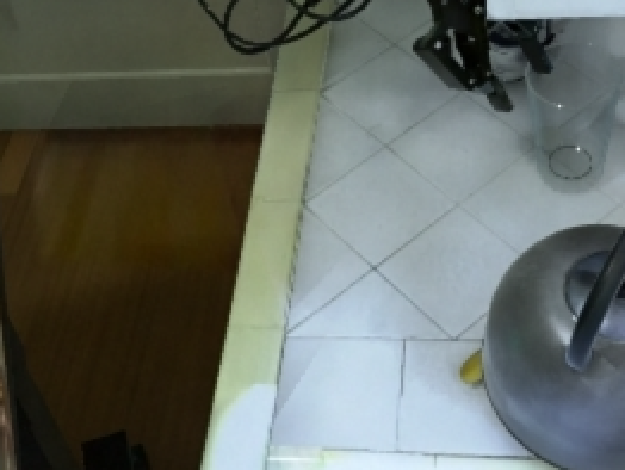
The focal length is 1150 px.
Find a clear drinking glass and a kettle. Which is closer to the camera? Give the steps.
Clear drinking glass: pixel (580, 70), depth: about 110.0 cm
Kettle: pixel (552, 409), depth: about 87.0 cm
Depths: 87.0 < 110.0
Closer to the camera: kettle
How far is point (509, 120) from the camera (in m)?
1.205
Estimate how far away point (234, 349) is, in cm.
104.0
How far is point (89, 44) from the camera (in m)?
2.359
